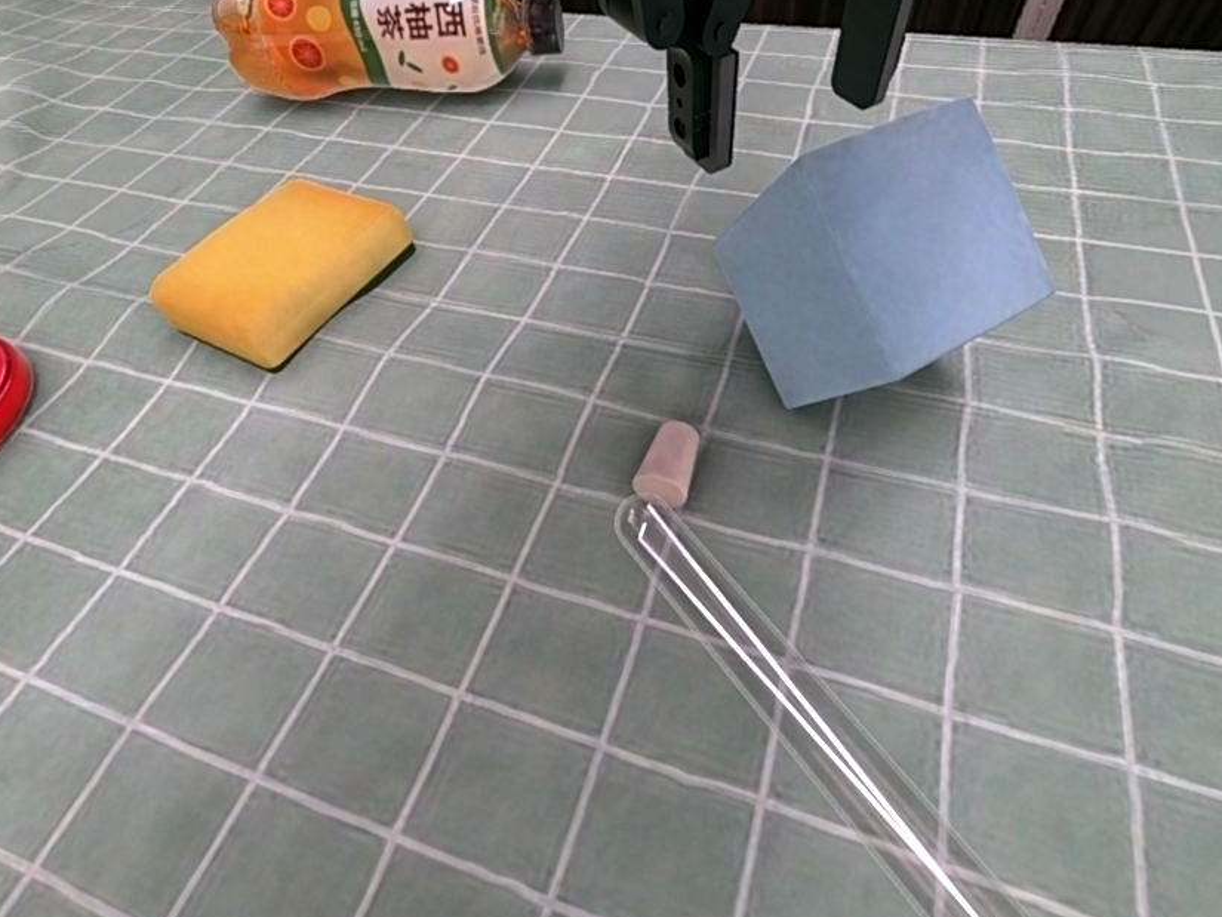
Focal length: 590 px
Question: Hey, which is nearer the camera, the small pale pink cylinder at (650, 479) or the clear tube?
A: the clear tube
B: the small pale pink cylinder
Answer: A

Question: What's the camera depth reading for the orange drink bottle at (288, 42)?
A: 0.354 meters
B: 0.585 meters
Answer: A

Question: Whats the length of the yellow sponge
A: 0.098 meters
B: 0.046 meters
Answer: A

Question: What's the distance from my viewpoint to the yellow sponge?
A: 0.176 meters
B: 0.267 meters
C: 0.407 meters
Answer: B

